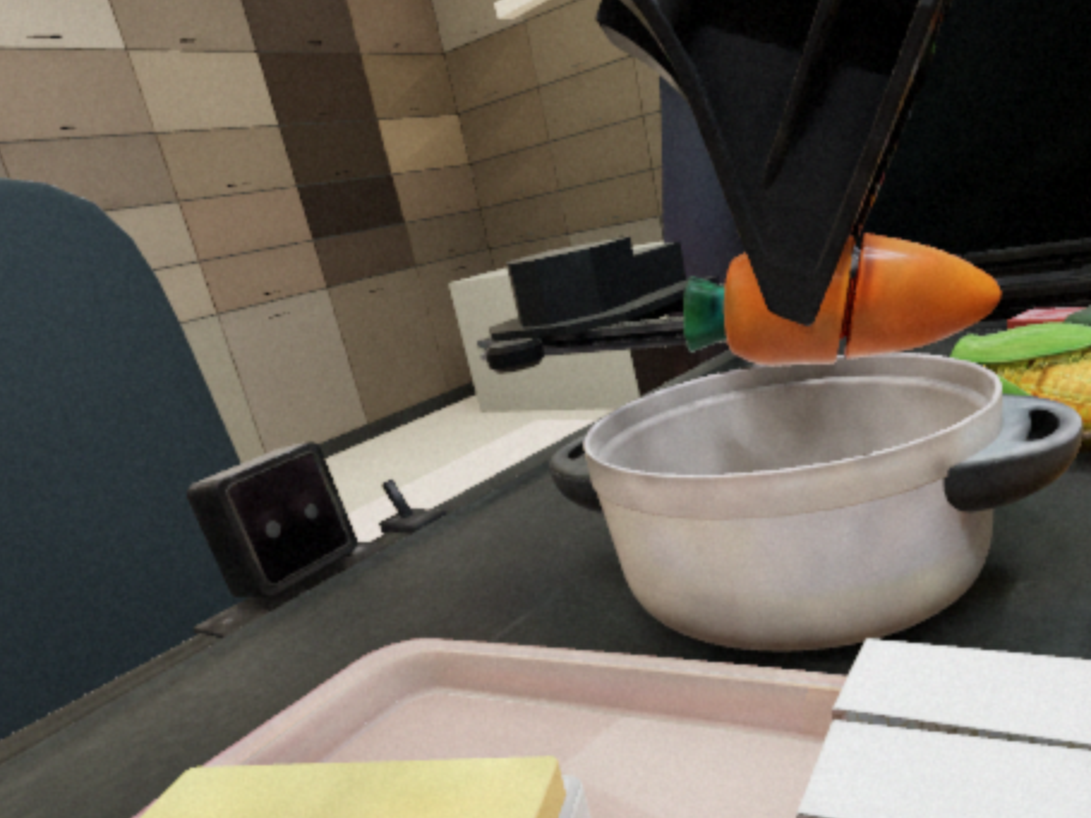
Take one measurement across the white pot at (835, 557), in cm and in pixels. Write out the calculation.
True size ≈ 11.1 cm
Edge pixels: (609, 528), (1059, 475)
Apparent size = √((1059 - 609)² + (528 - 475)²) = 453 px
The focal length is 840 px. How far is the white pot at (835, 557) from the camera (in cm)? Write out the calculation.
Distance = focal length · true size / apparent size = 840 · 11.1 / 453 = 20.6 cm
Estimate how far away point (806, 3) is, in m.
0.20
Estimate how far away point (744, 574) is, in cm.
20.5
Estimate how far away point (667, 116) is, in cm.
90.8
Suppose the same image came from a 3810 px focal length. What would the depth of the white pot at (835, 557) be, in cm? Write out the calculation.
Distance = focal length · true size / apparent size = 3810 · 11.1 / 453 = 93.4 cm
